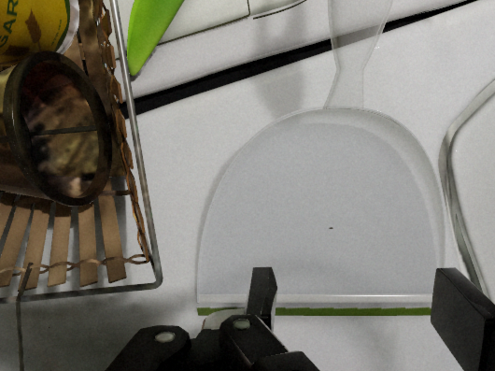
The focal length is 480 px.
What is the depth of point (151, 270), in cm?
39.1
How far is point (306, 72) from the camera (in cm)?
34.3
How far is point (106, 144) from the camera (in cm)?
31.9
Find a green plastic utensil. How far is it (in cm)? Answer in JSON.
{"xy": [155, 21], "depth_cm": 31.0}
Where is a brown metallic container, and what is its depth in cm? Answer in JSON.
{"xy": [32, 126], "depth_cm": 31.7}
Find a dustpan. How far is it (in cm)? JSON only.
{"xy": [288, 209], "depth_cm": 37.3}
